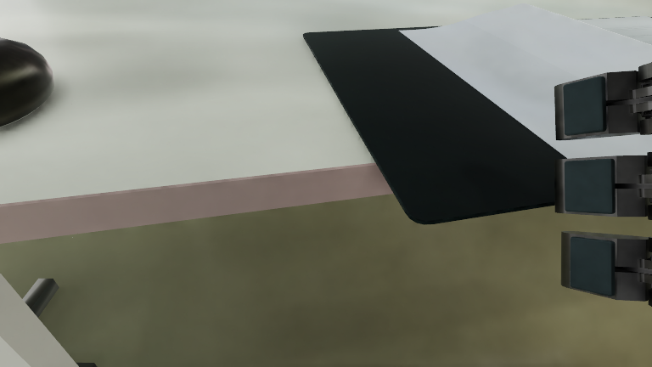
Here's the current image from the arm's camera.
### Find the real distance, not the image one, between the point at column 430, row 109 and the point at column 444, row 162. (in centimetres)
7.0

### Which is nearer to us in this shot, the point at column 444, row 162 or the point at column 430, row 109?
point at column 444, row 162

### Depth to the point at column 380, row 110, please. (in centimetres)
25.9

### Which has the larger depth value, the point at column 527, row 24 or the point at column 429, row 188?
point at column 527, row 24

### Would you say the point at column 353, row 39 is behind the point at column 332, row 65, depth-wise, from the camera's view?
Yes

### Determine the distance from the point at column 332, row 65 to the point at column 429, row 188. (in centimetres)
18.7

